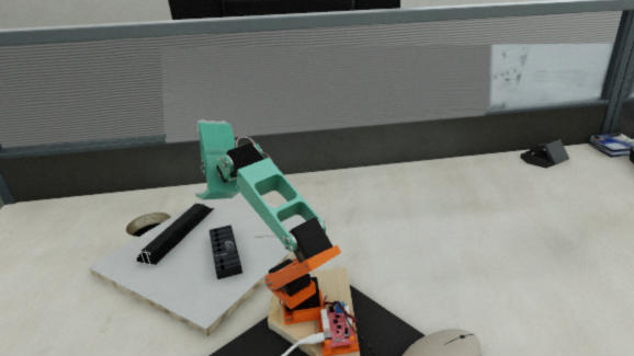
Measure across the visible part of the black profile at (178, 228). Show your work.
Physical size ≈ 15.0 cm
Opposite edges: (142, 263), (204, 204)
Size in pixels = √((204 - 142)² + (263 - 204)²) = 86 px
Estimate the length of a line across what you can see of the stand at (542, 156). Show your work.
Physical size ≈ 10.1 cm
Opposite edges: (526, 163), (564, 147)
Size in pixels = √((564 - 526)² + (163 - 147)²) = 41 px
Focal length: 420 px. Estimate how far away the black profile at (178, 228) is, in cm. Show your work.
Depth = focal length × physical size / size in pixels = 420 × 15.0 / 86 = 73.3 cm
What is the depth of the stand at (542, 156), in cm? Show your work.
Depth = focal length × physical size / size in pixels = 420 × 10.1 / 41 = 103.5 cm
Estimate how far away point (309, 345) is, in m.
0.506
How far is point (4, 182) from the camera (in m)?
0.857
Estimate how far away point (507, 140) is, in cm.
101.8
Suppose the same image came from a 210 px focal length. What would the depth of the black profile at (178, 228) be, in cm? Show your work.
Depth = focal length × physical size / size in pixels = 210 × 15.0 / 86 = 36.6 cm
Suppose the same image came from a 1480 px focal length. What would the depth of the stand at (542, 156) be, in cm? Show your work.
Depth = focal length × physical size / size in pixels = 1480 × 10.1 / 41 = 364.6 cm
